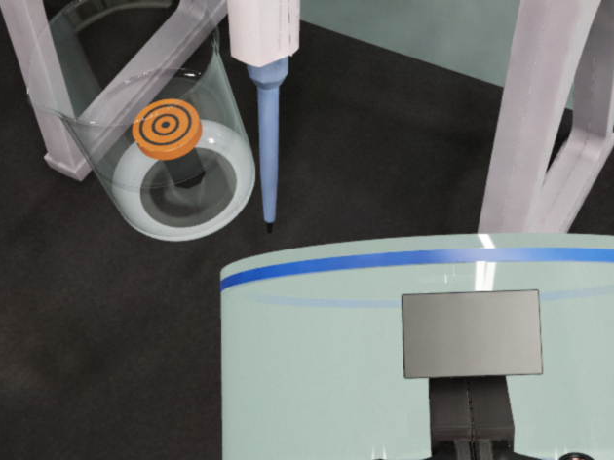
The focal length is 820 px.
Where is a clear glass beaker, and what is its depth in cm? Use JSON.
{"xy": [142, 110], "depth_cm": 46.3}
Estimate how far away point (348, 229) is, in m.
0.49
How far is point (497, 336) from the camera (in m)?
0.15
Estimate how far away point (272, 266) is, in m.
0.20
